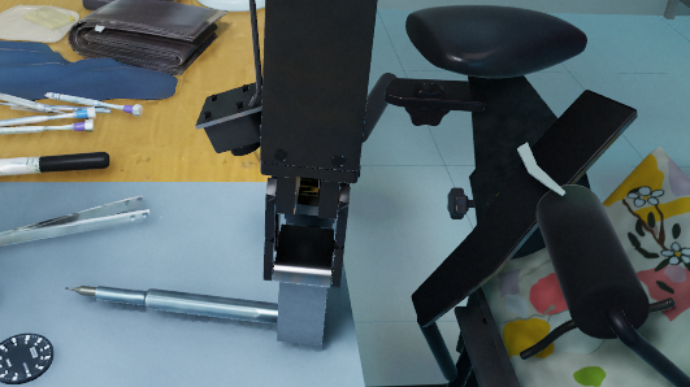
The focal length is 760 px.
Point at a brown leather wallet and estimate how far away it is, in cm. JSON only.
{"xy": [174, 24], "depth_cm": 69.3}
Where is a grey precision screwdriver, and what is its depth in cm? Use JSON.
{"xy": [225, 308], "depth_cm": 40.5}
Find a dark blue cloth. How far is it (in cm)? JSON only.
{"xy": [103, 77], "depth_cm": 65.6}
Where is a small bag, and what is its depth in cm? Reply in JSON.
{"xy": [22, 27], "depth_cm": 72.8}
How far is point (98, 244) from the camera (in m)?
0.47
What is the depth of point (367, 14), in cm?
27.2
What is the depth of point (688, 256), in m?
0.79
